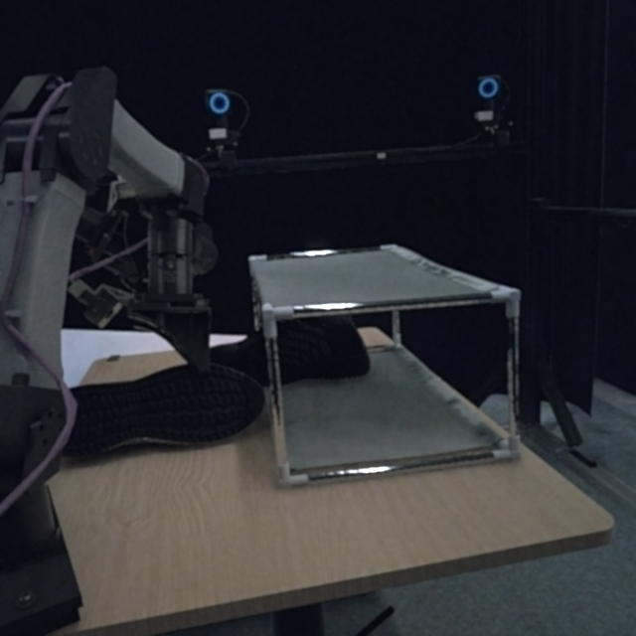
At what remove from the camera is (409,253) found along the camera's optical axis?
37.35 inches

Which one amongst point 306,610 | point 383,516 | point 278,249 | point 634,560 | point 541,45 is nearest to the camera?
point 306,610

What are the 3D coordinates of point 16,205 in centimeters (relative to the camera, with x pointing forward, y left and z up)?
(52.0, 27.2, 10.2)

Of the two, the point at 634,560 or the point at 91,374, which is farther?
the point at 634,560

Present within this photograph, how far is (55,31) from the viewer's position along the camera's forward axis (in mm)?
1845

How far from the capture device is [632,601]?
126.1 centimetres

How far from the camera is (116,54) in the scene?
72.87 inches

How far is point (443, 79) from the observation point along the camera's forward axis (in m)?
2.016

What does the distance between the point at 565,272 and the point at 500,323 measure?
0.435 meters

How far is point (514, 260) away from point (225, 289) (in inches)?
43.99

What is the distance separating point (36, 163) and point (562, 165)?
1.838m

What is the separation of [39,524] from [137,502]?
0.139 m

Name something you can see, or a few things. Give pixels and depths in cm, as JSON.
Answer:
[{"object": "black sneaker", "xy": [188, 392], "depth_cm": 74.1}]

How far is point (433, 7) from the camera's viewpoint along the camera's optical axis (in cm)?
196.7

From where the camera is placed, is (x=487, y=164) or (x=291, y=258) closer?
(x=291, y=258)

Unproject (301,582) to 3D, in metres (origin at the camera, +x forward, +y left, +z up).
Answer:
(0.481, 0.014, -0.221)

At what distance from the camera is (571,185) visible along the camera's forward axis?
1.861 meters

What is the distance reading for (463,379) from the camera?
92.97 inches
